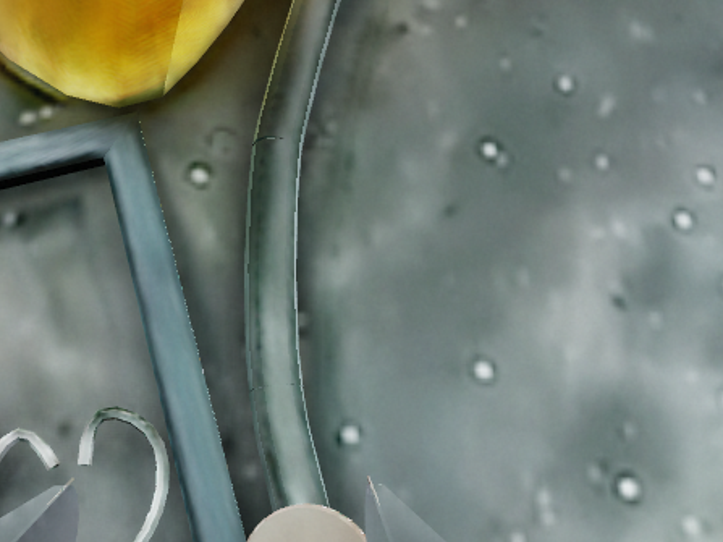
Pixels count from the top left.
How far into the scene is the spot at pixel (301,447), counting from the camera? 111 millimeters
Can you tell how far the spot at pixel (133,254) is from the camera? 125 millimeters
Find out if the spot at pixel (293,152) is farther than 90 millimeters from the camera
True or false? true
